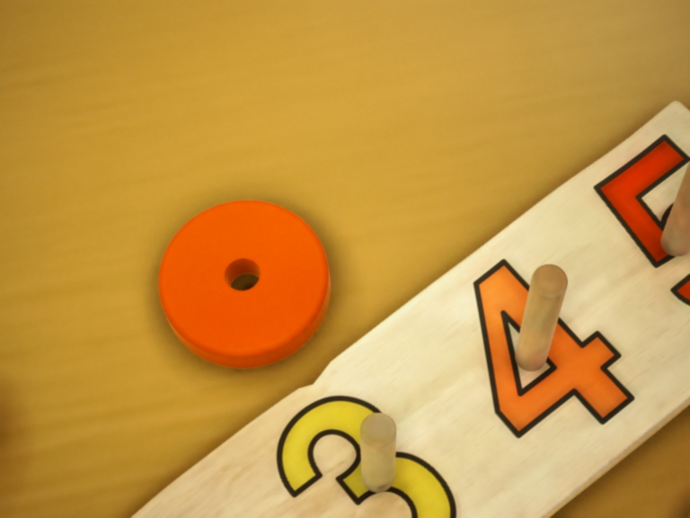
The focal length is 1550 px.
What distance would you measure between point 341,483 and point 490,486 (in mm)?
30

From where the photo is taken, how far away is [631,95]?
0.362 metres

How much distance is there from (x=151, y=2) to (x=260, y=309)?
92 mm

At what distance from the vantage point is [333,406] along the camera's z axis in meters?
0.321

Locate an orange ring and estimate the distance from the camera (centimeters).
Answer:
(208, 302), 33.5 centimeters

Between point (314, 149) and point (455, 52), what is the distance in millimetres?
42

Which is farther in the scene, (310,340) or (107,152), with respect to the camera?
(107,152)

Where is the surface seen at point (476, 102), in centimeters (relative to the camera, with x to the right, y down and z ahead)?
(3.1, -3.7, 36.4)

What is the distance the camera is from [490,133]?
360mm

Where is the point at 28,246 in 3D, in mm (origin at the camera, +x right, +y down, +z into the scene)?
(-73, -3, 355)

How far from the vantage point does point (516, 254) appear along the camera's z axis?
0.333 metres

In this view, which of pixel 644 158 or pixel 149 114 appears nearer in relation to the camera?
pixel 644 158

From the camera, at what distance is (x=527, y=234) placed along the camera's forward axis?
1.098 ft

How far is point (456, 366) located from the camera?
32.3 cm

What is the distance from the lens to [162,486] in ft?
1.082

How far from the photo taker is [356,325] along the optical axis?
342 millimetres

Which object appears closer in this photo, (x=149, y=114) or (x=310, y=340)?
(x=310, y=340)

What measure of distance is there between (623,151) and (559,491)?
0.259 feet
